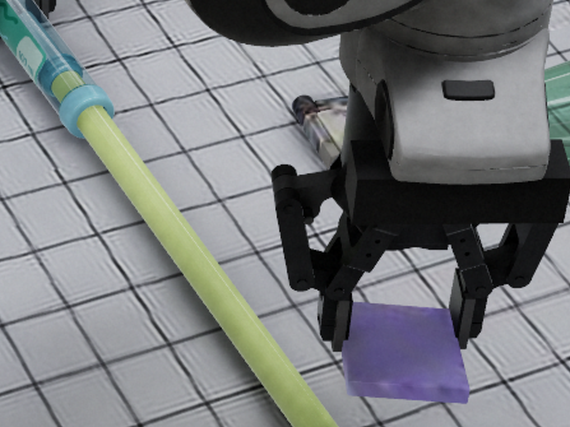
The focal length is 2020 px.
(1) Can you estimate how far point (320, 137) is from the purple square block at (380, 366)?
Solution: 27.5 centimeters
(2) Can you estimate how far point (480, 88) is from point (469, 111)?
Solution: 1.1 centimeters
(3) Can you estimate how far point (503, 115) is from point (320, 267)?
Solution: 16.8 centimeters
(4) Can you estimate how far point (454, 96) is from point (499, 47)?
Solution: 3.1 centimeters
(5) Let me know the depth of the purple square block at (380, 366).
Solution: 96.4 centimeters
(6) Does point (469, 111) lie beyond 40 centimeters of the camera? (Y/N)
Solution: Y
